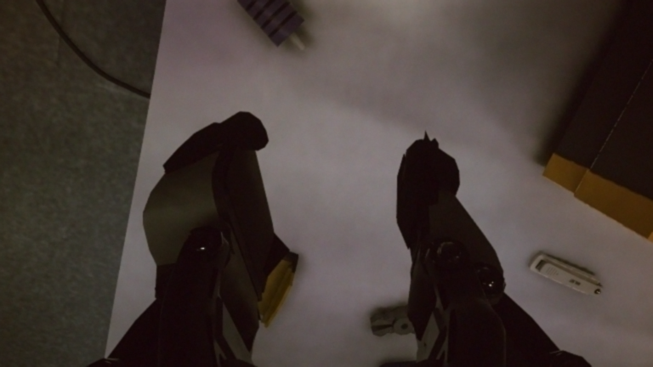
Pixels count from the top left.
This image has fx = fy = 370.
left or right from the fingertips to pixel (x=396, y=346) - right
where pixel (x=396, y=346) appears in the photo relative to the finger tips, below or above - below
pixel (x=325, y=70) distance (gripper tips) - 12.2 centimeters
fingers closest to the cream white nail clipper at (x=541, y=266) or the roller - the roller
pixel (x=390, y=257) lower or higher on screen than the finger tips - lower
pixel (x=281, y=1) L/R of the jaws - left
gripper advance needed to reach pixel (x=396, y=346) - 2.4 centimeters
